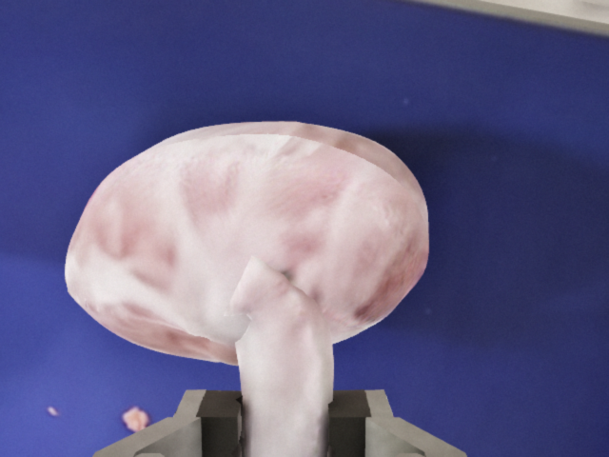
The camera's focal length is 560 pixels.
As far as I can tell, the spot at pixel (412, 78) is 0.20 m from the camera.
Along the camera's viewing axis, the spot at pixel (452, 69) is 0.20 m out.
Taking depth into account, the spot at pixel (535, 367) and the spot at pixel (398, 43) are 0.13 m apart.
The estimated depth of the spot at pixel (459, 236) from the camera is 0.21 m.
The z-distance from the camera to the spot at pixel (458, 126) is 0.20 m.
Measured from the camera, the spot at pixel (398, 43) is 0.20 m away.
The estimated depth of the spot at pixel (535, 367) from the camera is 0.22 m.
Relative to the camera, the spot at pixel (420, 66) sits at a depth of 0.20 m.
